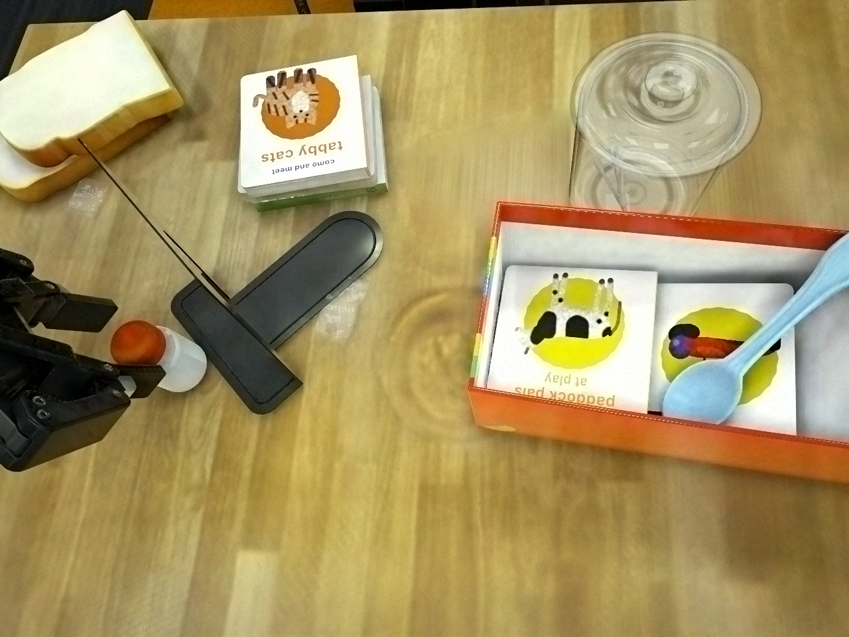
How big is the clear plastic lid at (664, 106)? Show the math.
Physical span ≈ 9.9 cm
Edges: (569, 106), (762, 106)
Span in the image = 762 - 569 = 193 px
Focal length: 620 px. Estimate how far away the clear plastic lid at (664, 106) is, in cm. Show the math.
Depth = focal length · physical span / span in the image = 620 · 9.9 / 193 = 31.8 cm
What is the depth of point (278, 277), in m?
0.436
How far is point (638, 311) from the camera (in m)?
0.357
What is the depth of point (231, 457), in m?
0.396
